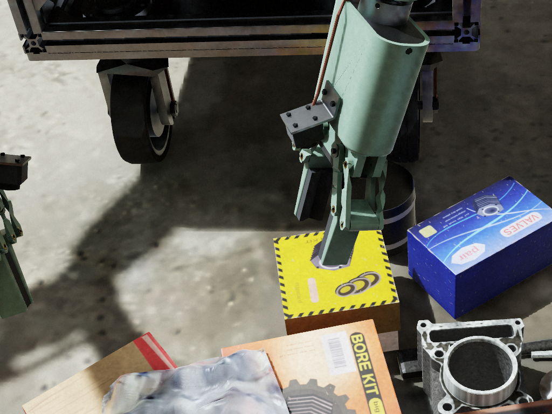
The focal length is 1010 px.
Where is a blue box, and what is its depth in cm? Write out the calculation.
Position in the image: (467, 273)
Opposite edges: (417, 282), (549, 206)
Size in the image = √((549 - 417)² + (282 - 206)²) = 152 px
Real size ≈ 17.3 cm
Depth = focal length × real size / size in the image = 1010 × 17.3 / 152 = 115.0 cm
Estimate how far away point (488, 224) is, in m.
1.136
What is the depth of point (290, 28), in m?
1.126
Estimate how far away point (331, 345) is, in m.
1.020
